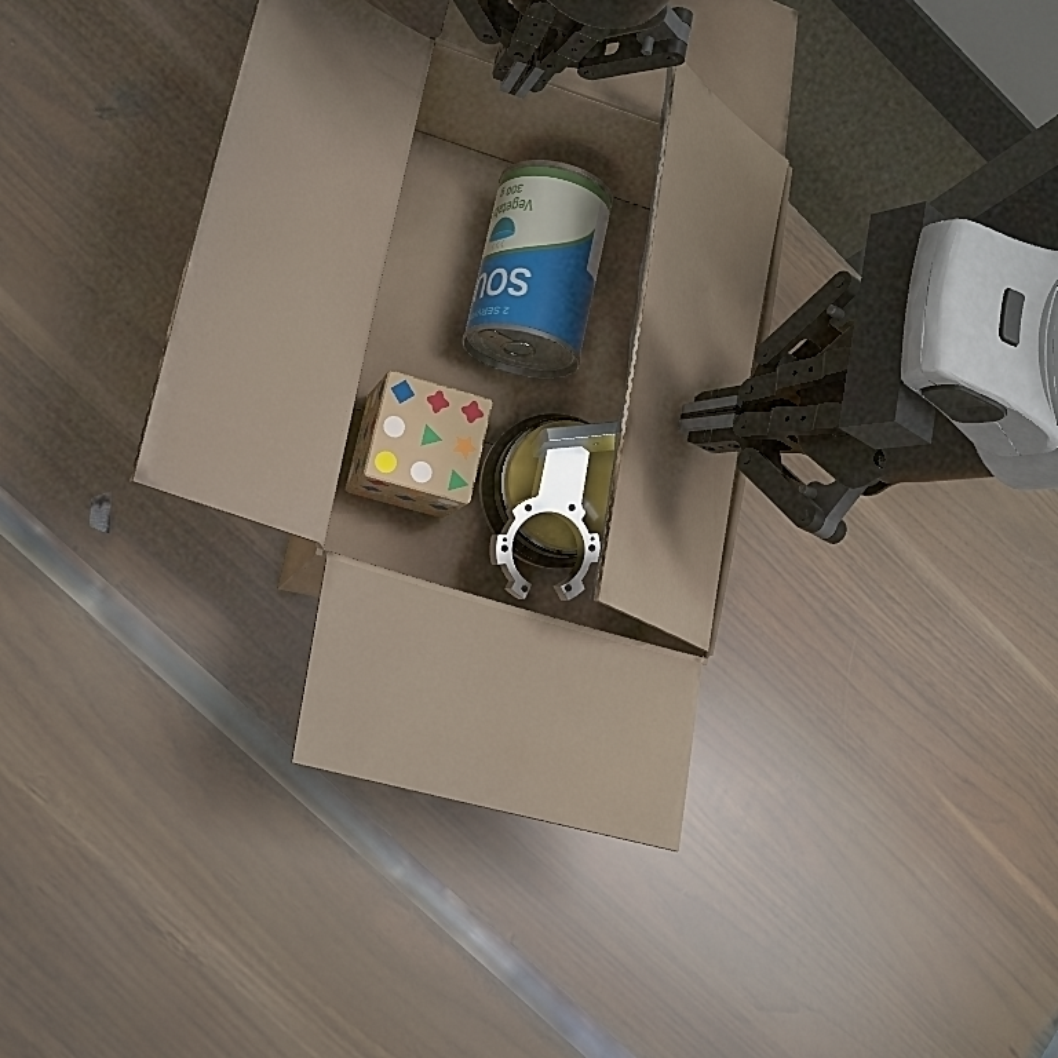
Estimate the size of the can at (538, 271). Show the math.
True size: about 12.1 cm
Edges: (515, 374), (564, 162)
Apparent size = sqrt((564 - 515)^2 + (374 - 162)^2) = 218 px
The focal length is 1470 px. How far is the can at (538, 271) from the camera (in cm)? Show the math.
Depth = focal length * true size / apparent size = 1470 * 12.1 / 218 = 81.6 cm
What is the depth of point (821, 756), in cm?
87.2
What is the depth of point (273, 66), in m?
0.691
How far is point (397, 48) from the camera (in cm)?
74.5
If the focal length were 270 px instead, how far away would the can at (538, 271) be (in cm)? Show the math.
Depth = focal length * true size / apparent size = 270 * 12.1 / 218 = 15.0 cm
